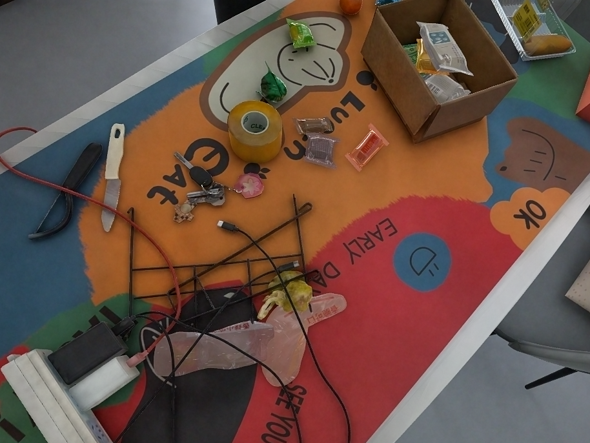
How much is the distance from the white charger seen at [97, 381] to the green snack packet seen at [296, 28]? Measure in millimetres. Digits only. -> 589
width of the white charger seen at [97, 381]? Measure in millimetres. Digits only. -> 31
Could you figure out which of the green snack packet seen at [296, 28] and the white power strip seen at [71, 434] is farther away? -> green snack packet
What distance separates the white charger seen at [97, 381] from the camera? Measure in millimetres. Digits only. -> 393
